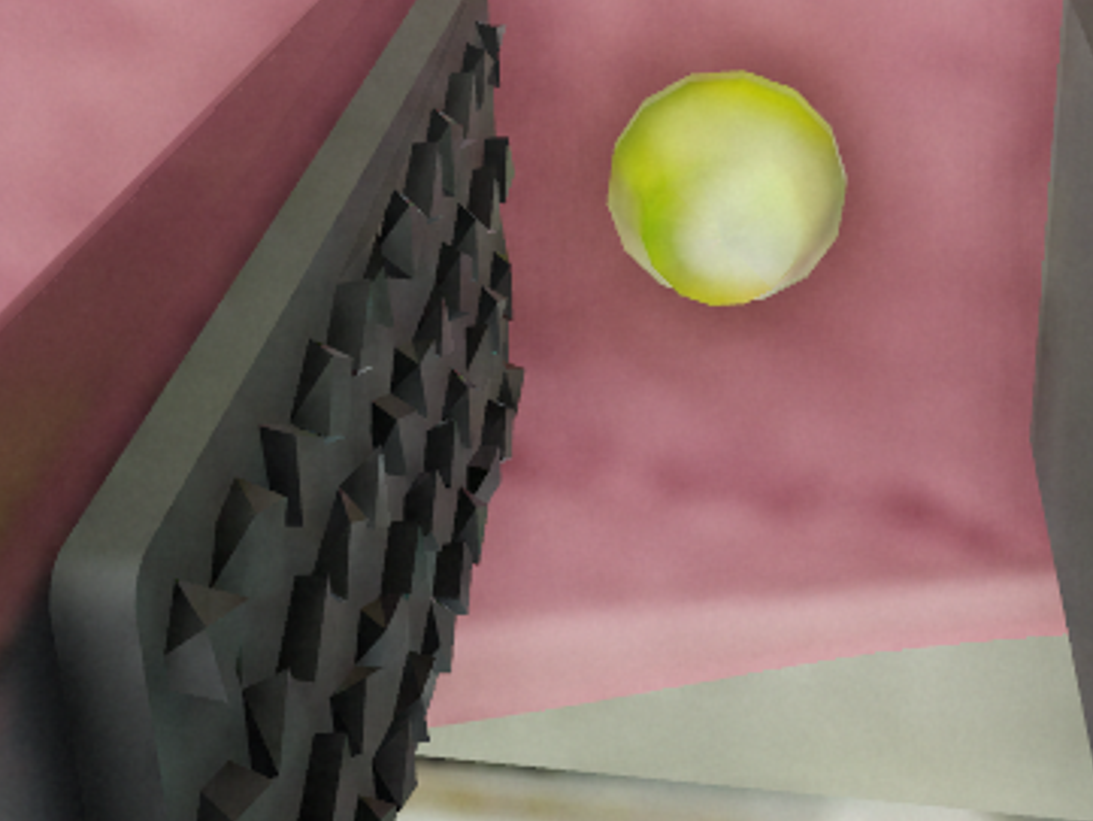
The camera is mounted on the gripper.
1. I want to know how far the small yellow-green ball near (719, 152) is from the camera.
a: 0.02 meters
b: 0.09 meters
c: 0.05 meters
b
